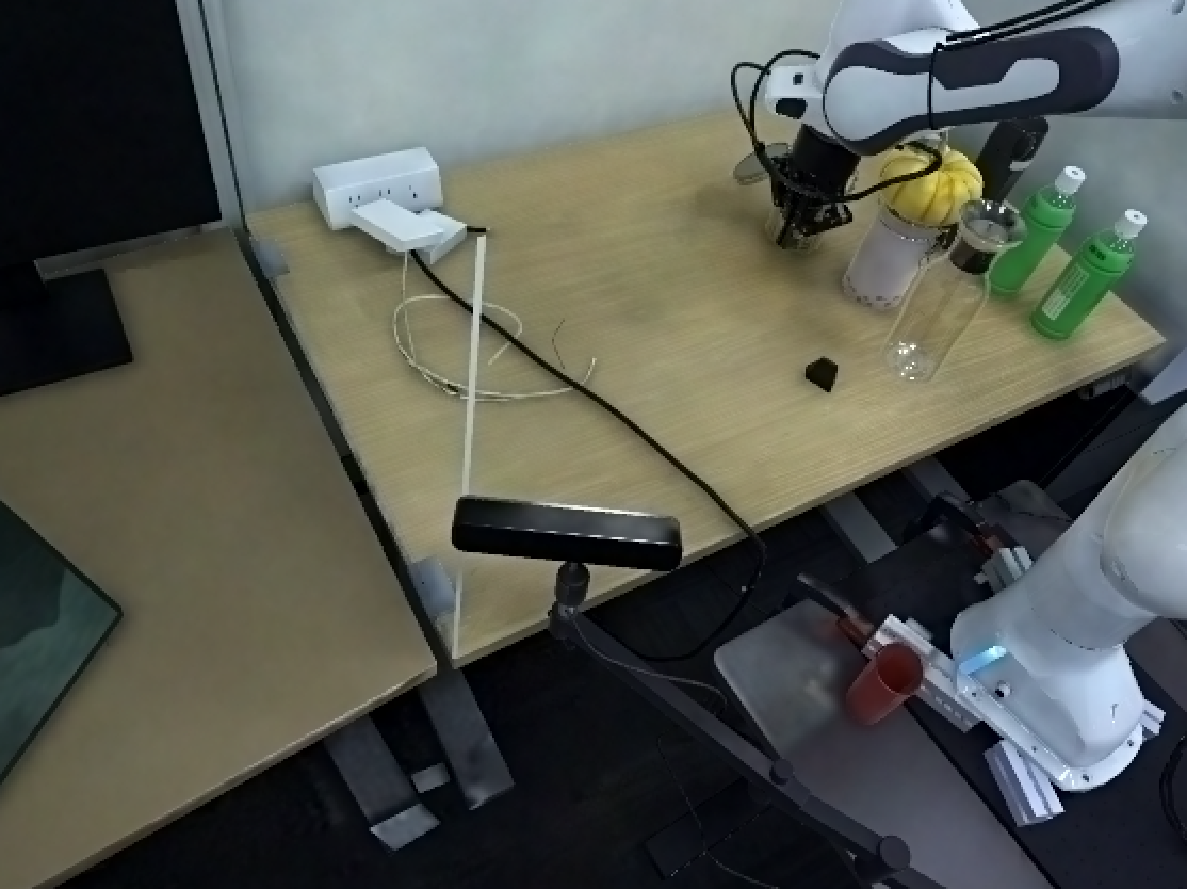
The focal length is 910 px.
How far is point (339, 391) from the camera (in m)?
1.122
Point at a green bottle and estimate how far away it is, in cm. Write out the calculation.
Location: (1100, 254)
Edge pixels: (1040, 333), (1122, 234)
Size in the image = sqrt((1122 - 1040)^2 + (333 - 234)^2) = 129 px
Real size: about 18.0 cm
Distance = focal length * real size / size in the image = 910 * 18.0 / 129 = 127.0 cm
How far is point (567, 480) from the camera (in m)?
1.085
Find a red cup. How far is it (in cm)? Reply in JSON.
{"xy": [874, 693], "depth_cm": 98.4}
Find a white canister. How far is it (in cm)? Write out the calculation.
Location: (900, 254)
Edge pixels: (858, 245), (916, 271)
Size in the image = sqrt((916 - 858)^2 + (271 - 245)^2) = 64 px
Real size: about 8.7 cm
Distance = focal length * real size / size in the image = 910 * 8.7 / 64 = 123.7 cm
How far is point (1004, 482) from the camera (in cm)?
202.3
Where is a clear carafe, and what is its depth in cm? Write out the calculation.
Location: (942, 308)
Edge pixels: (914, 283), (974, 319)
Size in the image = sqrt((974 - 914)^2 + (319 - 283)^2) = 70 px
Real size: about 8.6 cm
Distance = focal length * real size / size in the image = 910 * 8.6 / 70 = 111.8 cm
